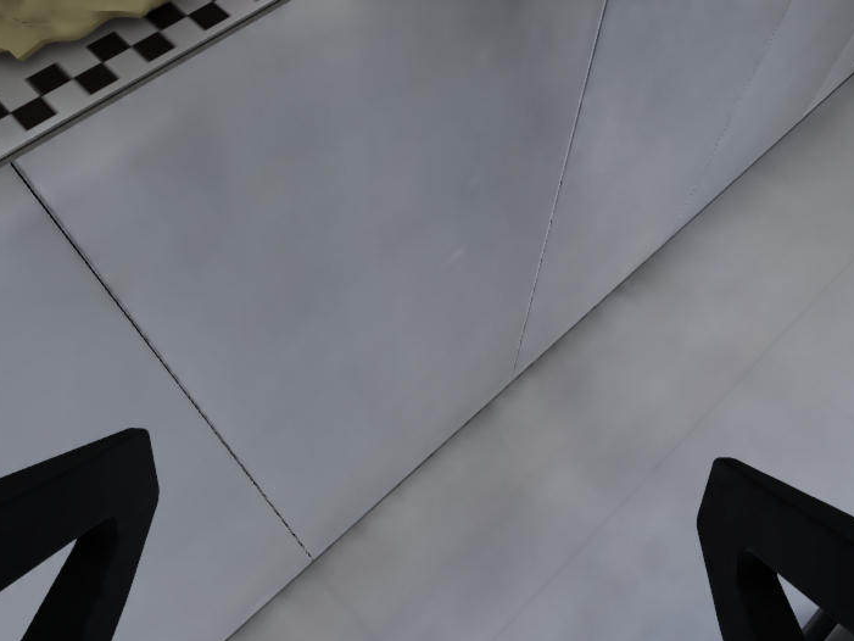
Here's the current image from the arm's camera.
Query: How far must the arm move sideways so the gripper is aligned with the spot at (28, 282)? [millimetres] Just the number. Use signs: + is left.
Result: +181
Query: How far do I shift left or right to line up with the spot at (269, 334)? [millimetres] Just the number. Positive means left.
Result: +117
Query: how much further forward from the fingertips to the spot at (28, 282)
[millimetres] Just the number.
Result: 190
Query: How far away does the spot at (269, 334) sit from the point where this was shot? [millimetres] Just the number.
Result: 483
